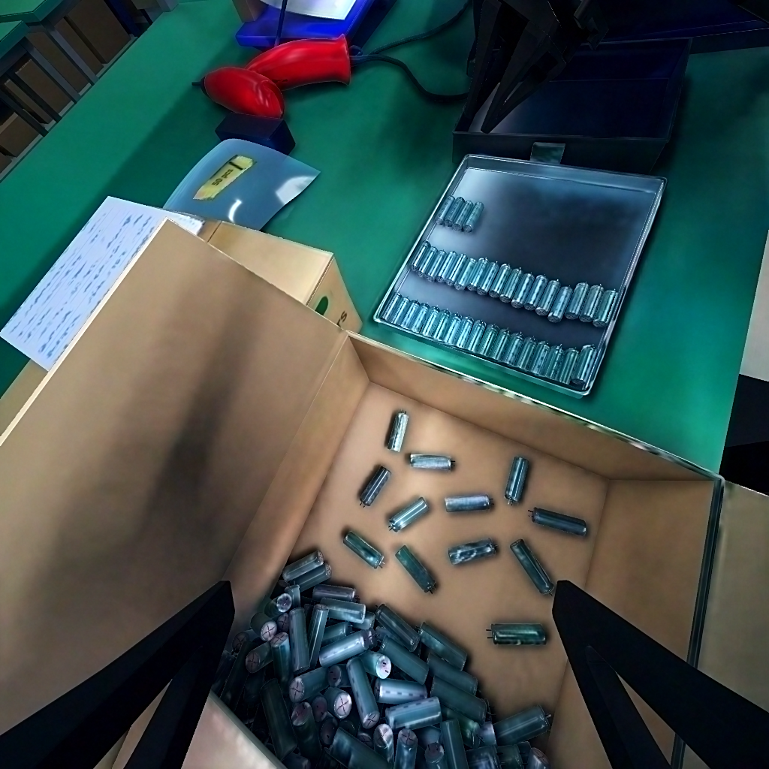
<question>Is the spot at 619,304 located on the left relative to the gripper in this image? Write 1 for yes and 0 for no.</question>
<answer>0</answer>
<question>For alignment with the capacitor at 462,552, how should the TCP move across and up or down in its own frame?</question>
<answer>Go 6.7 centimetres right and 12.7 centimetres down.</answer>
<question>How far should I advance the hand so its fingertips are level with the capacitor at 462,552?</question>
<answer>Around 14.8 centimetres to go.</answer>
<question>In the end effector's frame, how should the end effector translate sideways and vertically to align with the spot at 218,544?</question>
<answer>Go 11.0 centimetres left and 6.1 centimetres down.</answer>
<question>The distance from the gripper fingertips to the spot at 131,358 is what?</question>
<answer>About 14.2 centimetres straight-line.</answer>
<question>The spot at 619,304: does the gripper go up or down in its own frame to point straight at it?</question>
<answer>You'd move up.</answer>
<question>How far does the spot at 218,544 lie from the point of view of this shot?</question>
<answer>Close to 19.1 centimetres.</answer>
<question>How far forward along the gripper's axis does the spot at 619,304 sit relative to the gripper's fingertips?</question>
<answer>Roughly 24.8 centimetres ahead of the tips.</answer>
